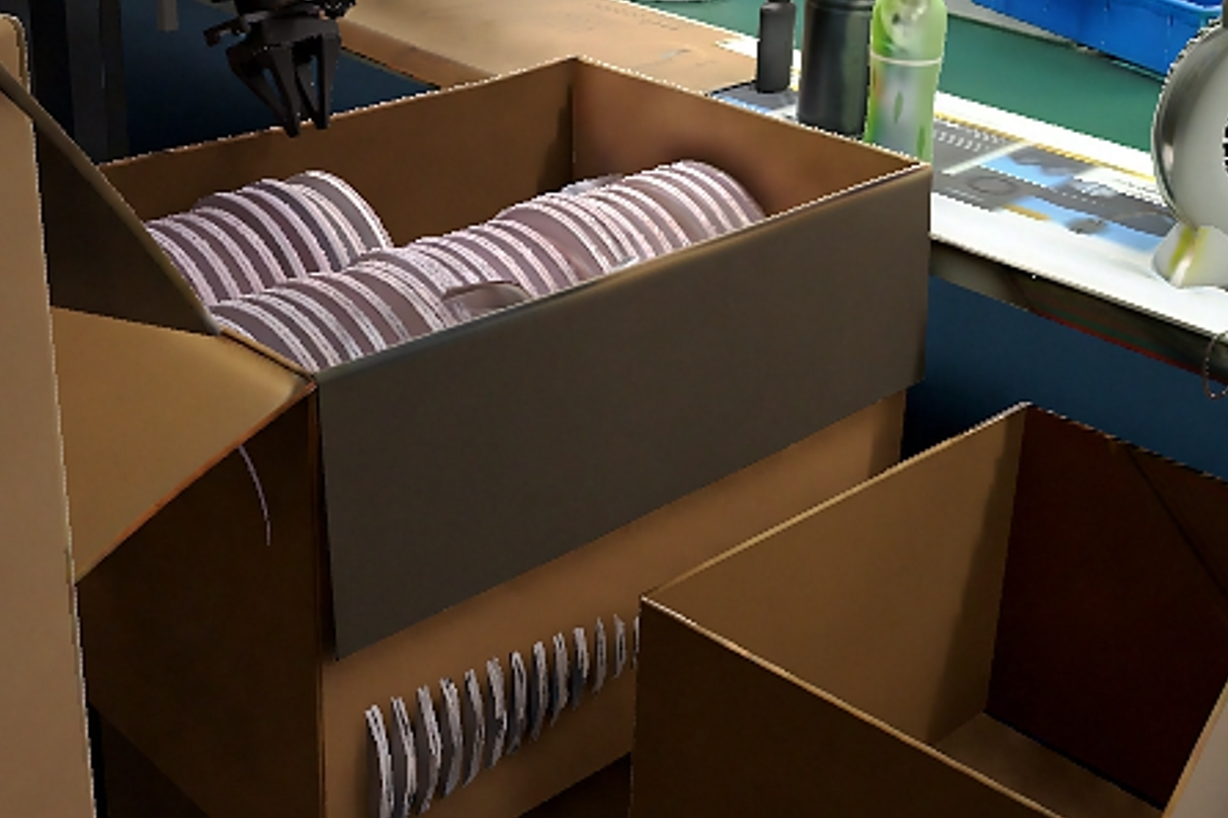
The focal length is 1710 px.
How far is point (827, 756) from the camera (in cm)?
105.0
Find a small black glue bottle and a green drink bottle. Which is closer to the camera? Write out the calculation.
Small black glue bottle: pixel (777, 26), depth ~ 176.0 cm
Green drink bottle: pixel (921, 37), depth ~ 149.6 cm
Compare the depths: 149.6 < 176.0
Closer: green drink bottle
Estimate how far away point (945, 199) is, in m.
1.521
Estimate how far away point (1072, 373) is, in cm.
299.3
